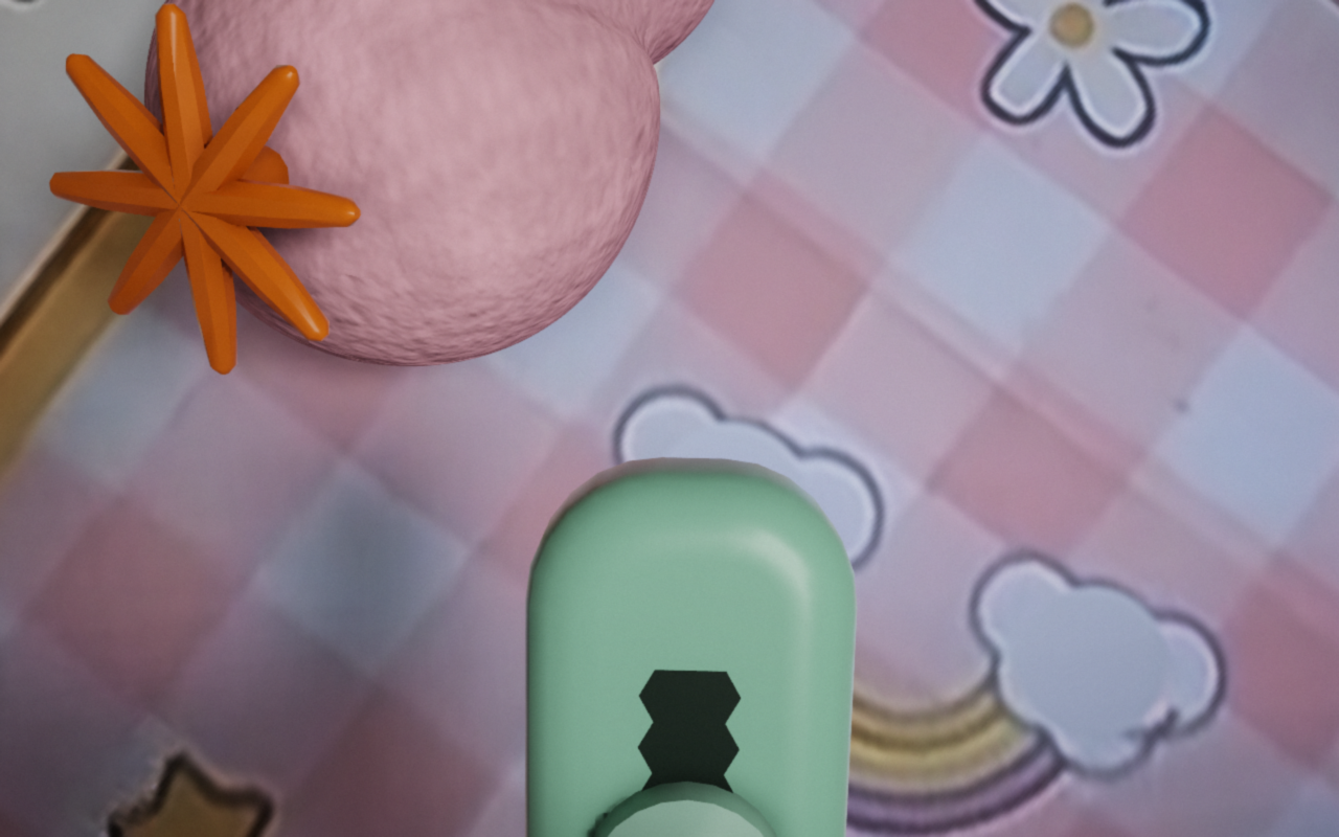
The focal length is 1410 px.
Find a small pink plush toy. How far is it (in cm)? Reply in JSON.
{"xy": [263, 132], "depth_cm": 15.0}
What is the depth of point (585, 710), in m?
0.102
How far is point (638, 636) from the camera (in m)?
0.102
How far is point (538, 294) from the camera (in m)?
0.182
